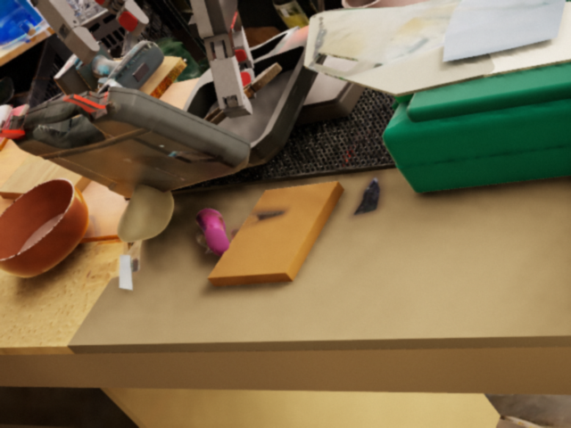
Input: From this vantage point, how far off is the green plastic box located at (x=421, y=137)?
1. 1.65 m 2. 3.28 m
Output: 1
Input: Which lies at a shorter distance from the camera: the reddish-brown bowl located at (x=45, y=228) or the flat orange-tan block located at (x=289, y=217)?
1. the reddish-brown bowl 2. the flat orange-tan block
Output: 2
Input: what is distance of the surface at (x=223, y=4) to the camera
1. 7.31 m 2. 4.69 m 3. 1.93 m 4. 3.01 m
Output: 3
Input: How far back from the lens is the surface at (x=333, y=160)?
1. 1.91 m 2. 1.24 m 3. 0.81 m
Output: 1
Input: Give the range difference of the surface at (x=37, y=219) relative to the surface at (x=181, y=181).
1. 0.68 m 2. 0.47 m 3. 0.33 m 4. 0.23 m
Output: 3
